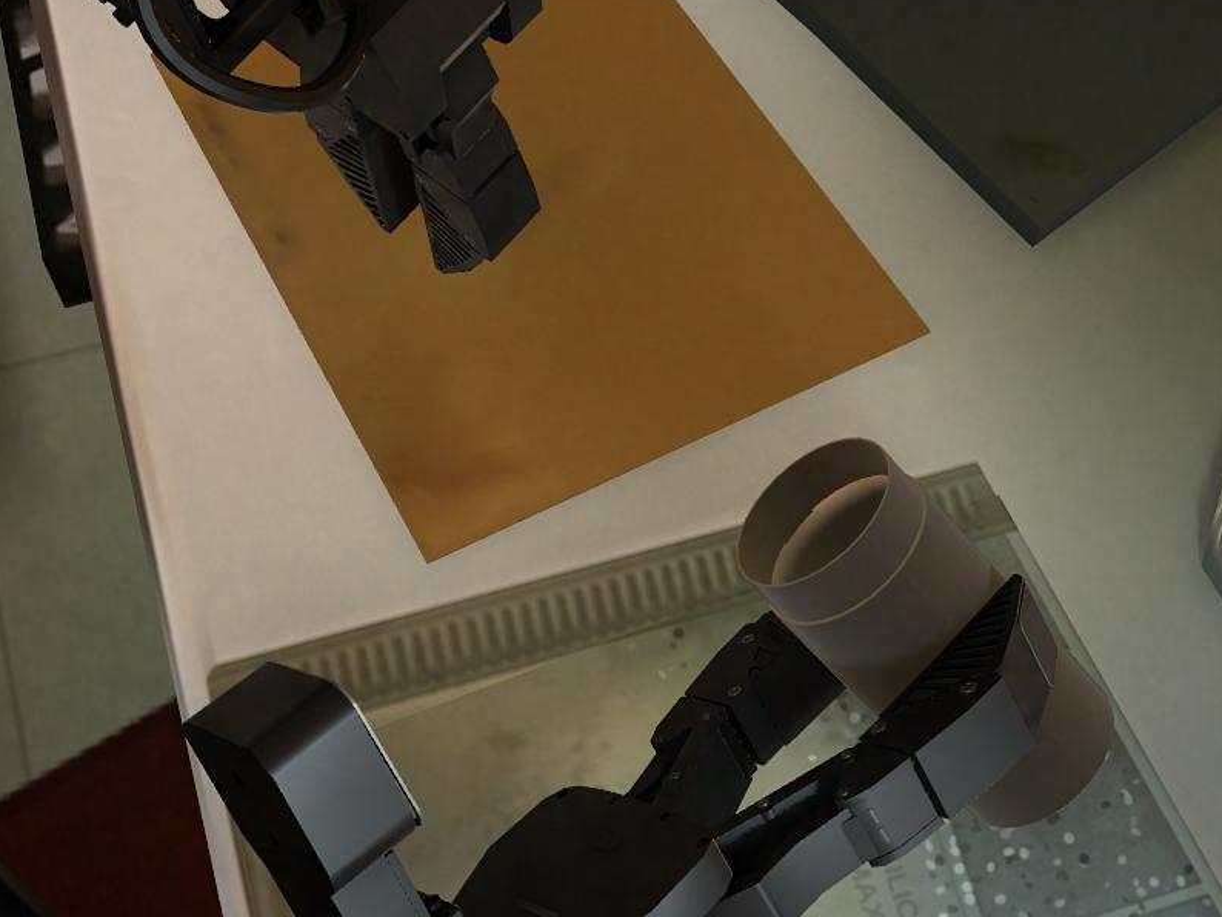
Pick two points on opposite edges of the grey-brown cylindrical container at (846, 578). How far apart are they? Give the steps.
Actual size: about 5.7 cm
Opposite edges: (793, 632), (930, 495)
Apparent size = sqrt((930 - 793)^2 + (632 - 495)^2) = 194 px
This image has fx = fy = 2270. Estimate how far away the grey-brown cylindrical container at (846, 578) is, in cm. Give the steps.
Distance = focal length * actual size / apparent size = 2270 * 5.7 / 194 = 66.7 cm
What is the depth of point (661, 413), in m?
0.82
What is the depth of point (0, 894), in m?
1.13
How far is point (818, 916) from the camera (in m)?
0.75
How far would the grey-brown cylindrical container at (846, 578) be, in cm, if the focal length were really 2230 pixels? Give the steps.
Distance = focal length * actual size / apparent size = 2230 * 5.7 / 194 = 65.5 cm
